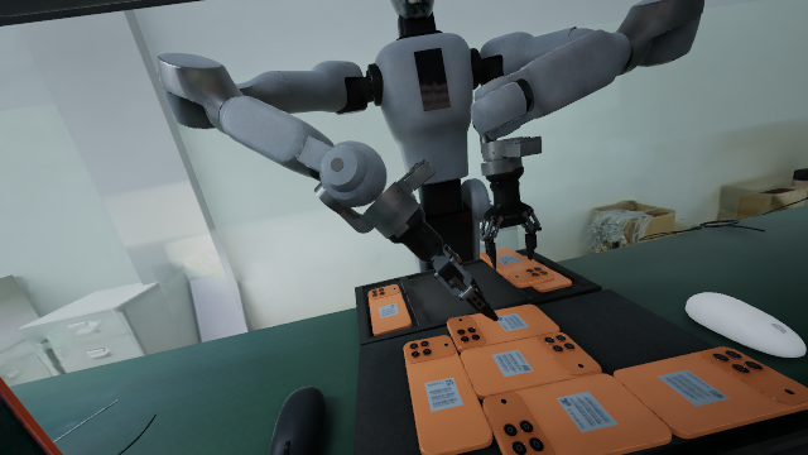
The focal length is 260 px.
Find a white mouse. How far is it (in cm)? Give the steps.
Location: (729, 311)
Edges: (738, 342), (755, 308)
Apparent span = sqrt((755 - 738)**2 + (342 - 308)**2) = 38 px
Real span ~ 5.4 cm
Depth = focal length * real span / apparent span = 260 * 5.4 / 38 = 36.9 cm
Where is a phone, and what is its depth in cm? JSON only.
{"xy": [525, 276], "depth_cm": 47.4}
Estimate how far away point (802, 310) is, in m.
0.395
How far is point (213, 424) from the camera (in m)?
0.381
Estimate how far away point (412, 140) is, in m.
0.690
